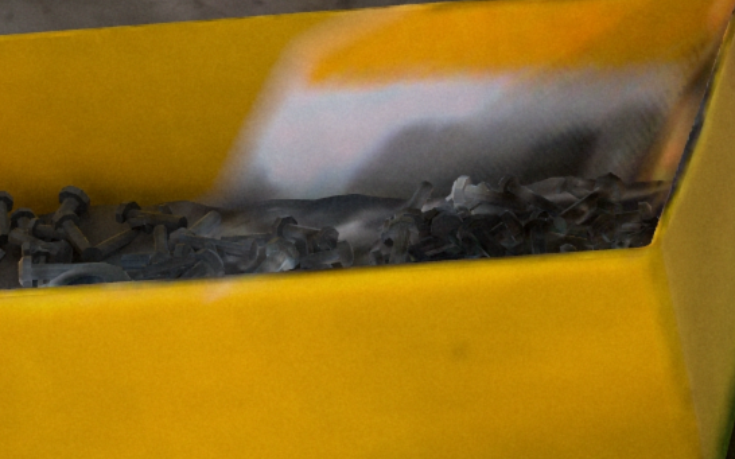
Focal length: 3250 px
What's the distance to the loose bolt @ (404, 229) from the camera position? A rough figure will do. Answer in a sentence. From where the picture was taken, the loose bolt @ (404, 229) is about 24 inches away.
How far does pixel (489, 330) lie from the point of view of this shot? A rough figure will do. Answer in a sentence. The distance from the camera to pixel (489, 330) is 21 inches.
How far back from the lens is pixel (267, 197)? A rough figure will do. Answer in a sentence. The picture puts pixel (267, 197) at a depth of 25 inches.
Measure the straight-line distance from pixel (452, 290) to pixel (148, 109). A rough figure will do. Answer in a sentence. The 3D distance between pixel (452, 290) and pixel (148, 109) comes to 5 inches.
how far between the loose bolt @ (404, 229) and pixel (158, 446)
A rough figure will do. Answer in a sentence. The distance separating the loose bolt @ (404, 229) and pixel (158, 446) is roughly 3 inches.
Is pixel (426, 199) farther from the camera than pixel (452, 290), or is it the other way around? Answer in a sentence. For pixel (426, 199) versus pixel (452, 290), the deeper object is pixel (426, 199).
